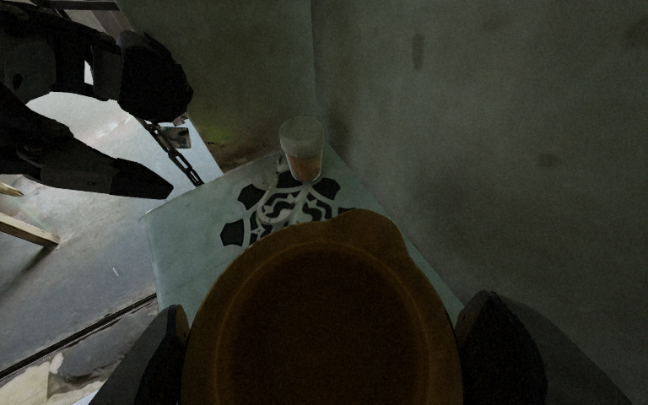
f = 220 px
What is the depth value of point (x=412, y=310)? Roughly is fine.
0.14 meters
Which is the closer of the two, the dark metal chain @ (x=187, y=171) or point (x=331, y=15)?
point (x=331, y=15)
Next: the dark door rail @ (x=130, y=310) or point (x=549, y=109), which is closer to the camera?
point (x=549, y=109)
Camera distance of point (x=376, y=297)? Roughly is fine.
0.19 meters
